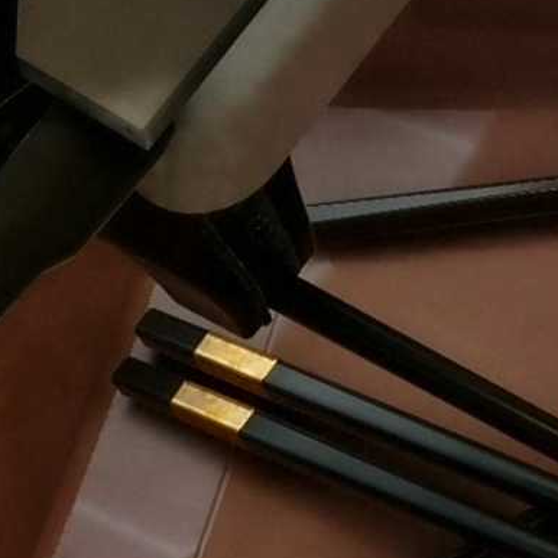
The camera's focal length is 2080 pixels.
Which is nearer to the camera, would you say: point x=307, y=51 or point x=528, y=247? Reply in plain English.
Point x=307, y=51 is closest.
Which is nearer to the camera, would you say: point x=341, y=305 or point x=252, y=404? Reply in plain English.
Point x=341, y=305 is closest.
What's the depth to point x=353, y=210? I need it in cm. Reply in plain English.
Roughly 42.7cm from the viewpoint.
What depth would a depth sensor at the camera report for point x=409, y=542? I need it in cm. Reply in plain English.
It's about 38.9cm away.
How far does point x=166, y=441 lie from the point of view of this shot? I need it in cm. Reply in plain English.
42.4cm or so.
